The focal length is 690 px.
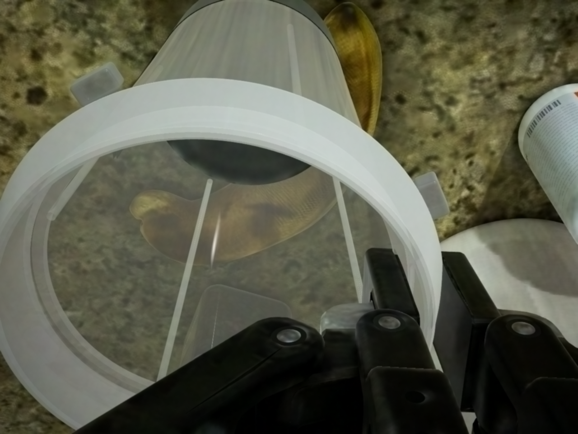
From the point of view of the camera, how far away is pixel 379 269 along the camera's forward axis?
15.3 centimetres

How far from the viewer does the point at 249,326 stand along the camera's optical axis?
4.75 inches

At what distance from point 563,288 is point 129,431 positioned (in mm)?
280

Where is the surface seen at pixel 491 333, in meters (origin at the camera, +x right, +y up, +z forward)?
(0.036, -0.021, 0.123)

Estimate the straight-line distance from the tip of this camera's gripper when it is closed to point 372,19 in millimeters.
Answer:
186

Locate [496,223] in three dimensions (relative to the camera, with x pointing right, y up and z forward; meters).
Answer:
(0.113, -0.004, 0.377)

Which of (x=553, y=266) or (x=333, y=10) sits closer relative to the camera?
(x=333, y=10)

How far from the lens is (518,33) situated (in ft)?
1.064

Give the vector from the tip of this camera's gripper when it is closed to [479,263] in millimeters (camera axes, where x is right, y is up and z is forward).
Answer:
(68, -7, 186)

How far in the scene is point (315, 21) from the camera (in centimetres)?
25.2

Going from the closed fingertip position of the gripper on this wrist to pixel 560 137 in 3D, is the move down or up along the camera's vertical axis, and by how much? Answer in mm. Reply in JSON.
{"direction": "up", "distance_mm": 53}

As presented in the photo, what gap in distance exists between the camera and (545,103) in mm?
331

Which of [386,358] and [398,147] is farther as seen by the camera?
[398,147]

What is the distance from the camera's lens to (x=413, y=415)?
0.090 meters

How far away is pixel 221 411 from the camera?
0.100 metres

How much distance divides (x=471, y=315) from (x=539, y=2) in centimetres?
23.2

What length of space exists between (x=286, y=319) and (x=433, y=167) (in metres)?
0.256

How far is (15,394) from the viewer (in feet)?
1.493

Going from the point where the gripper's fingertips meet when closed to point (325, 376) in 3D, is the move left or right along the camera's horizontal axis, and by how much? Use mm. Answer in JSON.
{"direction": "left", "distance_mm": 24}

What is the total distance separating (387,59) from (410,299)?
21.4 centimetres

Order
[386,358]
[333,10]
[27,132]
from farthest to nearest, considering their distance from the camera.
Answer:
[27,132]
[333,10]
[386,358]

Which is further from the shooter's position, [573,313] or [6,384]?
[6,384]

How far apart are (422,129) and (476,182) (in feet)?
0.147

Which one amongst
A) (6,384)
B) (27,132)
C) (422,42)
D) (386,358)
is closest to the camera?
(386,358)

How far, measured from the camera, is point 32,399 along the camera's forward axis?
18.01 inches

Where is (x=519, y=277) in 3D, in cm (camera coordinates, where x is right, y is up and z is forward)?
(11.3, -3.0, 33.7)

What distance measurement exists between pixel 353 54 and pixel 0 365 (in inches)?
11.97
